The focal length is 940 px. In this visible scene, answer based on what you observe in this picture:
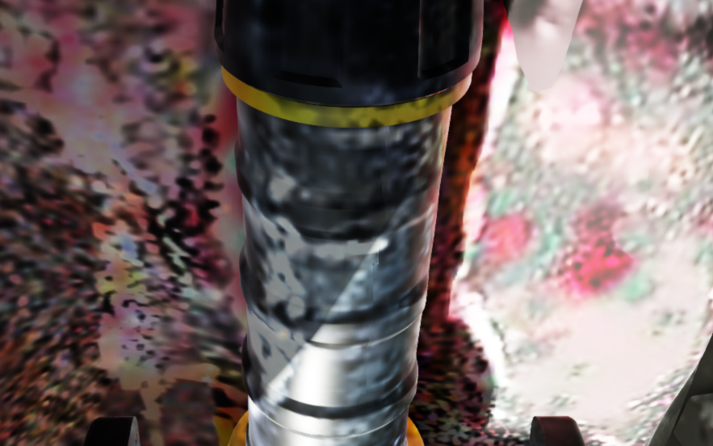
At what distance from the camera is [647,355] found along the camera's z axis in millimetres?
258

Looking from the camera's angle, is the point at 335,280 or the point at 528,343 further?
the point at 528,343

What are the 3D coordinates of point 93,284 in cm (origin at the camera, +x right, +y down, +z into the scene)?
(-6.8, 1.6, 23.8)

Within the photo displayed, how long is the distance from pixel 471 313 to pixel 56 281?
10.6 cm

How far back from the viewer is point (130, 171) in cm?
20.7

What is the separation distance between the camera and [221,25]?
18.2 centimetres

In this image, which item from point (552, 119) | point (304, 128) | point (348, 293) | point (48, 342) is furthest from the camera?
point (48, 342)

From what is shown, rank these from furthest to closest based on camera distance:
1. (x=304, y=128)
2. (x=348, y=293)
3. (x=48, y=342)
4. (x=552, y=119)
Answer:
(x=48, y=342) > (x=552, y=119) > (x=348, y=293) > (x=304, y=128)

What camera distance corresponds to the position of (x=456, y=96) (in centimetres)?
17.8

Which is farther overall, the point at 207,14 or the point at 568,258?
the point at 568,258

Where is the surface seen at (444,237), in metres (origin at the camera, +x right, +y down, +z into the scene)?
(0.021, 0.004, 0.230)

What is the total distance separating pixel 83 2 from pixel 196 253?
6.7 cm

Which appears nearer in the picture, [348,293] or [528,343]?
[348,293]

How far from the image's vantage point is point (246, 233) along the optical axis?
20.3 cm

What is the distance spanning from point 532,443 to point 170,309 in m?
0.121

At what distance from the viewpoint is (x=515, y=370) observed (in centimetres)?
26.3

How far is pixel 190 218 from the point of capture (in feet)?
0.707

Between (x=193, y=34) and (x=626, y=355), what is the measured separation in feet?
0.479

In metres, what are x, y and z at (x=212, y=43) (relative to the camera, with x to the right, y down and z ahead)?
(-0.030, -0.037, 0.192)

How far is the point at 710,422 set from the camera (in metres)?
0.441

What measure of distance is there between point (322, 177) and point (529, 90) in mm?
63

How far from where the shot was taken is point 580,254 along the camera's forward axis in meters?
0.237

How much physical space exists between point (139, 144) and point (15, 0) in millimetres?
39
